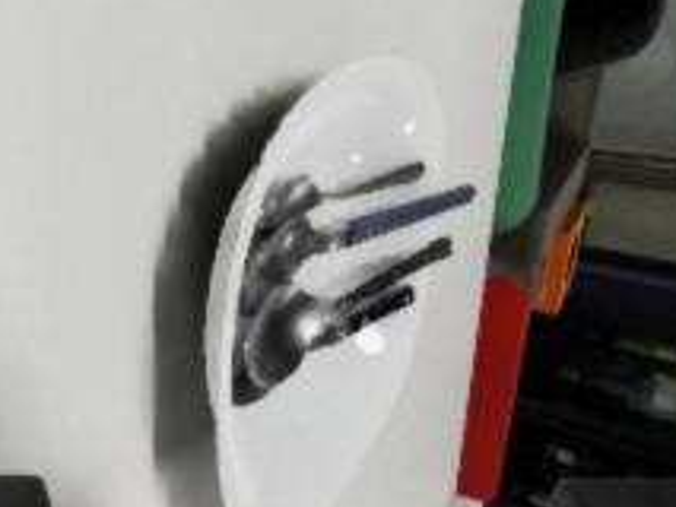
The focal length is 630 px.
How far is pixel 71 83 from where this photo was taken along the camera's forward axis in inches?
6.46

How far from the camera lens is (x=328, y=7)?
0.285m

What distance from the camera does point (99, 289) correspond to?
0.625 feet

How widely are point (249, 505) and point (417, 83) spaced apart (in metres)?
0.198

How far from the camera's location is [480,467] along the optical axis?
1.102m

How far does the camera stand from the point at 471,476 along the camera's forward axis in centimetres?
111.0

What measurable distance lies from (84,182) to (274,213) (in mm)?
103

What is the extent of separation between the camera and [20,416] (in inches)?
6.76

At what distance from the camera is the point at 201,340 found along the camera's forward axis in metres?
0.248

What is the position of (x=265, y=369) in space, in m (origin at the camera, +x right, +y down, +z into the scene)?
(-0.034, 0.048, 0.263)

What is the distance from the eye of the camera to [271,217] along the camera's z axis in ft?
0.874

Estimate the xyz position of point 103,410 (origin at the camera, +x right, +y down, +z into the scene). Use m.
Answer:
(-0.082, 0.052, 0.204)
